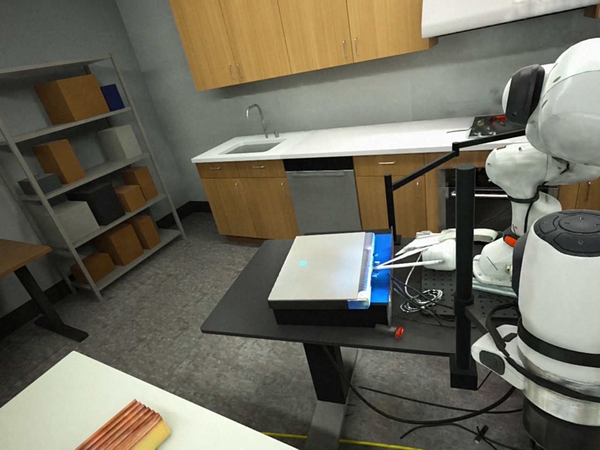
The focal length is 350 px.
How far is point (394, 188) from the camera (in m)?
1.34
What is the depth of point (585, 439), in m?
0.32
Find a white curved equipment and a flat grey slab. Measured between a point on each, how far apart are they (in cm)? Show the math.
White curved equipment: at (442, 256), depth ≈ 112.7 cm
Flat grey slab: at (323, 261), depth ≈ 117.4 cm
Gap in the image plane ≈ 37.9 cm
Depth gap = 117.4 - 112.7 = 4.7 cm
Straight-line distance = √(gap in the image plane² + depth gap²) = √(37.9² + 4.7²) = 38.2 cm
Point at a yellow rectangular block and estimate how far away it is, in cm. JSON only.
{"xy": [150, 439], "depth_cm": 79.7}
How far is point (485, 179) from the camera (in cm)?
198.1
